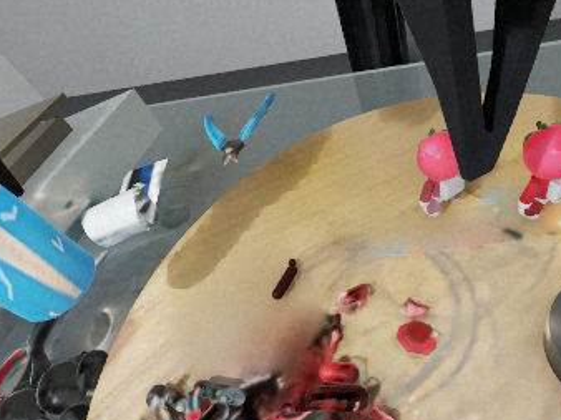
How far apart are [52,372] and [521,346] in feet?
0.877

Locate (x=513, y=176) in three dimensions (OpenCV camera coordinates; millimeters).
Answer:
(145, -19, 215)

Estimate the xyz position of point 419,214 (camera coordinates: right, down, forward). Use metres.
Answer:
(0.089, 0.005, 0.223)

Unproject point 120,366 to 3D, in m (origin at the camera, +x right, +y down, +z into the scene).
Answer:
(-0.099, 0.101, 0.231)

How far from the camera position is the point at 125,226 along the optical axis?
13.29 inches

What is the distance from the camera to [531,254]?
0.174 m

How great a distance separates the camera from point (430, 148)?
188mm

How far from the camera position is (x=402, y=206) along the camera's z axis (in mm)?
233

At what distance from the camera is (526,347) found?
14.4cm

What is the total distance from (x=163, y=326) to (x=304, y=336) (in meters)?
0.101

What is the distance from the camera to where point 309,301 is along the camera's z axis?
209mm

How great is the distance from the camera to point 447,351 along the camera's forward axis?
0.157 m

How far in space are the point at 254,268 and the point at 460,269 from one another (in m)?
0.129

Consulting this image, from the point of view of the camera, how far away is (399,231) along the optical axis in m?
0.219

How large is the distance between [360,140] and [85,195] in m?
0.288

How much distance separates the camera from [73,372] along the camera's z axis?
0.771 ft
